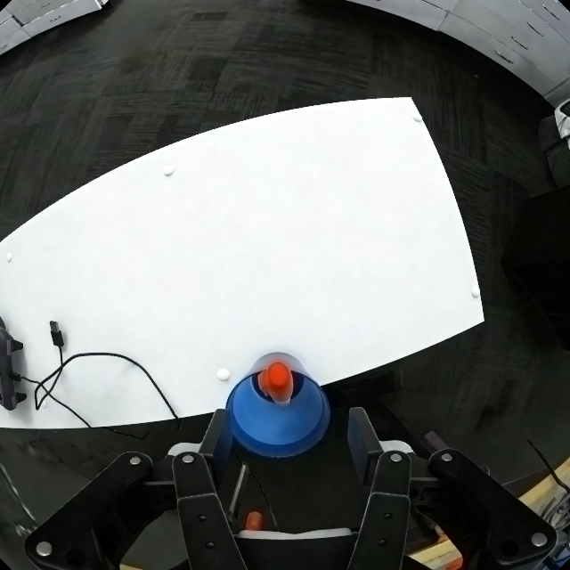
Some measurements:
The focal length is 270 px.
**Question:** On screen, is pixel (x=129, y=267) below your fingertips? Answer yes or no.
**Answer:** No.

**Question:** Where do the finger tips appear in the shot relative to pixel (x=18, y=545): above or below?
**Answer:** The finger tips appear above pixel (x=18, y=545) in the shot.

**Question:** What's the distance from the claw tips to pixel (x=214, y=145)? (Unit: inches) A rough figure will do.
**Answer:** The straight-line distance between the gripper tips and pixel (x=214, y=145) is 11 inches.

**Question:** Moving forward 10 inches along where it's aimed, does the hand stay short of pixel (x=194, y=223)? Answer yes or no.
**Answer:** No

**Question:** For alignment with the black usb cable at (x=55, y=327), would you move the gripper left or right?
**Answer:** In the photo, the black usb cable at (x=55, y=327) is found to the left of the gripper.

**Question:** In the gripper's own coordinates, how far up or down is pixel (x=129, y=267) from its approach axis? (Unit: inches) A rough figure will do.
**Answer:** The up/down move of the end effector in its own frame that lines it up with pixel (x=129, y=267) is 3 inches up.

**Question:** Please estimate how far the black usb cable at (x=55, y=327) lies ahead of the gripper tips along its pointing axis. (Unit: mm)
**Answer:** The axial distance from the jaws to the black usb cable at (x=55, y=327) is 118 millimeters.

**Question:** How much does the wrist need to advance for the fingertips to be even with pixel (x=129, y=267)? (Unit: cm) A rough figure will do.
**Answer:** Ignoring sideways offset, pixel (x=129, y=267) is ahead of the fingertips along the gripper's pointing direction by 14 centimeters.

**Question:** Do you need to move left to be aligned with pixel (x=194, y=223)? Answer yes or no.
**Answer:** Yes

